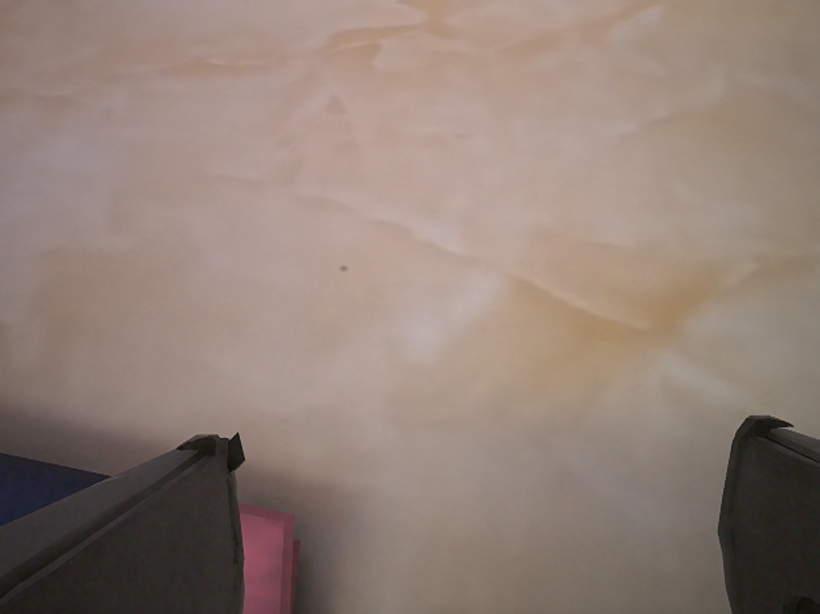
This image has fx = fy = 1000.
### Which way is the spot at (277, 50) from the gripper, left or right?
left

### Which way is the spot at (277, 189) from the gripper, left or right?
left

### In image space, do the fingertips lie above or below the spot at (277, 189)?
Below

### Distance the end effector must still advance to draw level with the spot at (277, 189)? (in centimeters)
12.3

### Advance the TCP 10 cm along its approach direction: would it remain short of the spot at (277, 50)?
Yes

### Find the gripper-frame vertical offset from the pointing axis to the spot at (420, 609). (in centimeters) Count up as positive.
-5.0

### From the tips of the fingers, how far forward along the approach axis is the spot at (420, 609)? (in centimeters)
4.7

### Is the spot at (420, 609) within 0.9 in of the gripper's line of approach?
No

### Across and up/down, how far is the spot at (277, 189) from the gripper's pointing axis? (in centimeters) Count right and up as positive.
-3.2, -1.1

